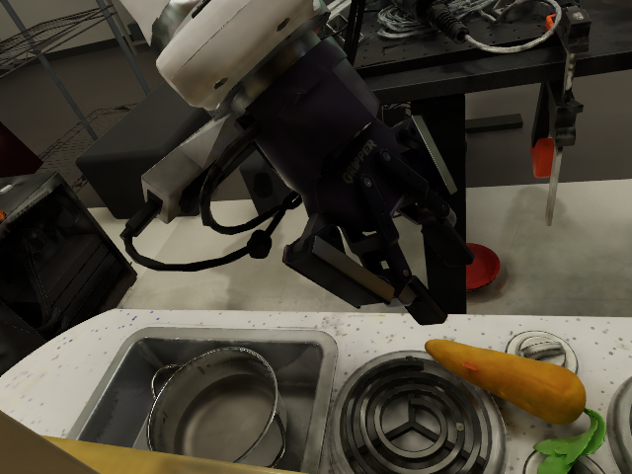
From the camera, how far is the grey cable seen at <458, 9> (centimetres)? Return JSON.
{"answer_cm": 53.3}
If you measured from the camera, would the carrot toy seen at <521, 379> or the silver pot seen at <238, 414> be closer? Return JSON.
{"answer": "carrot toy"}
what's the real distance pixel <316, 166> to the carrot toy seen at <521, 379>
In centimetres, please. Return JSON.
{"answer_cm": 21.7}
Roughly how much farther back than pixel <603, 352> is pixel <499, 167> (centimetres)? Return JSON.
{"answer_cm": 111.3}
